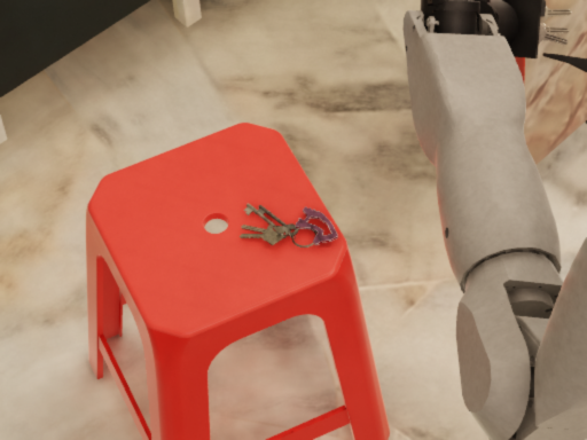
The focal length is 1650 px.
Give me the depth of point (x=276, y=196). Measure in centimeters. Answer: 214
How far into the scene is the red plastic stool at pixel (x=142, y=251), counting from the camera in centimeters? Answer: 209
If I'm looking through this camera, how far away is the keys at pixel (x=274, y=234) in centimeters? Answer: 209
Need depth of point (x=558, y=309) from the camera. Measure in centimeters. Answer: 133
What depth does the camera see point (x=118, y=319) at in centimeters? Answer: 251
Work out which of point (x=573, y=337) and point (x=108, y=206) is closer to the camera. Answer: point (x=573, y=337)
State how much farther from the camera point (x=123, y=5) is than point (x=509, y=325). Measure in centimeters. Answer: 117
